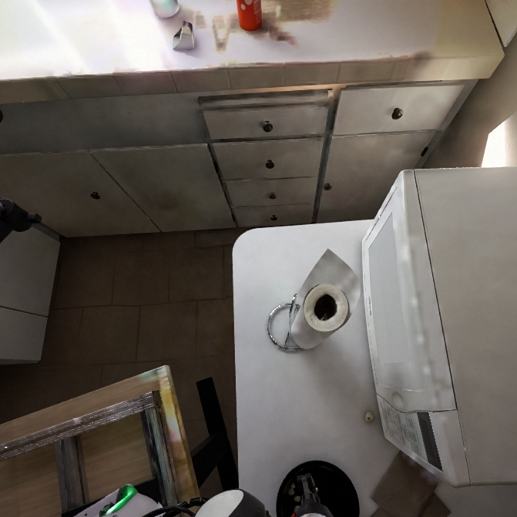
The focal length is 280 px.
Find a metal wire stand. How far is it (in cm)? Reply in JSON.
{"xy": [278, 345], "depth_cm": 73.9}
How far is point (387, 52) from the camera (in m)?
0.74
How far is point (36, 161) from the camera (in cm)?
103.8
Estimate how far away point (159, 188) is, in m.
1.23
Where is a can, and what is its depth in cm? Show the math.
Pixel: (248, 11)
Endpoints: (238, 16), (261, 14)
Apparent size = sqrt((261 - 238)**2 + (16 - 14)**2) = 23 px
Actual size ~ 6.4 cm
Depth = focal length * actual size / apparent size = 280 * 6.4 / 23 = 77.9 cm
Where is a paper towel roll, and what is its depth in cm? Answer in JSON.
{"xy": [330, 294], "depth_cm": 48.6}
